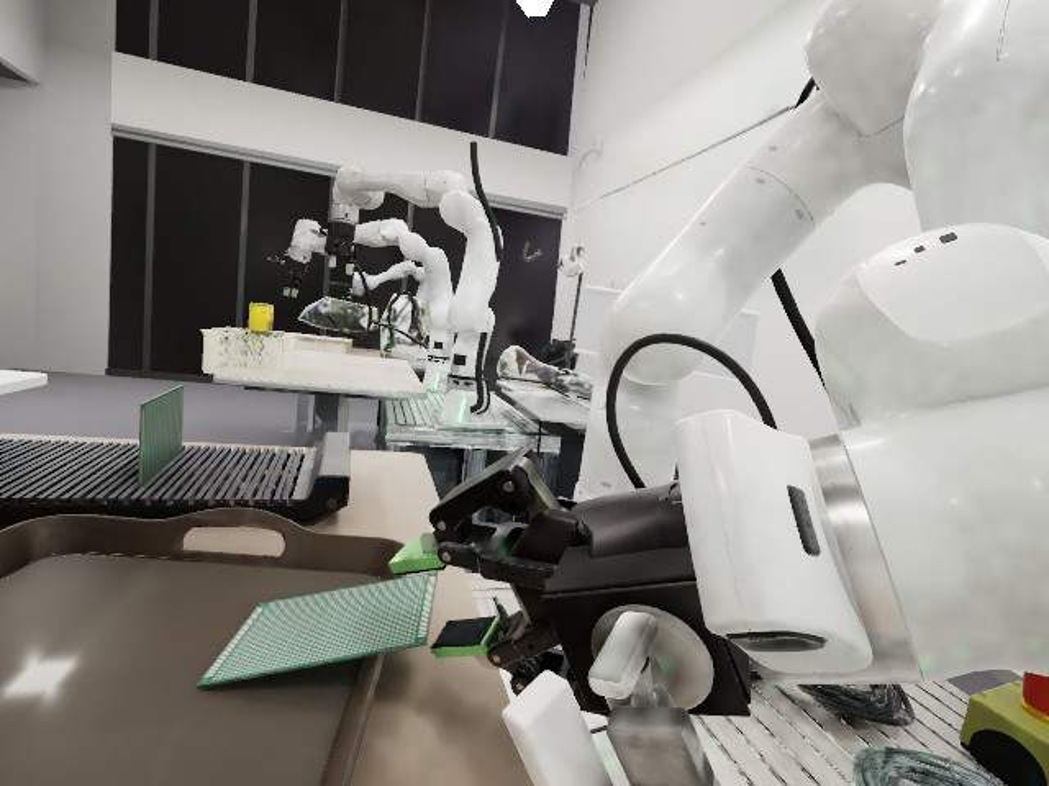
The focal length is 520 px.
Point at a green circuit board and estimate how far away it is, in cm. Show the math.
Pixel: (340, 626)
Opposite edges: (226, 646), (432, 607)
Span in the image = sqrt((432 - 226)^2 + (646 - 607)^2) = 210 px
True span ≈ 12.0 cm
Depth = focal length * true span / span in the image = 520 * 12.0 / 210 = 29.7 cm
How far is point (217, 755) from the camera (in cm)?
23.1
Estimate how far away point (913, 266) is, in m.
0.206
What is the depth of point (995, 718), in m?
0.471
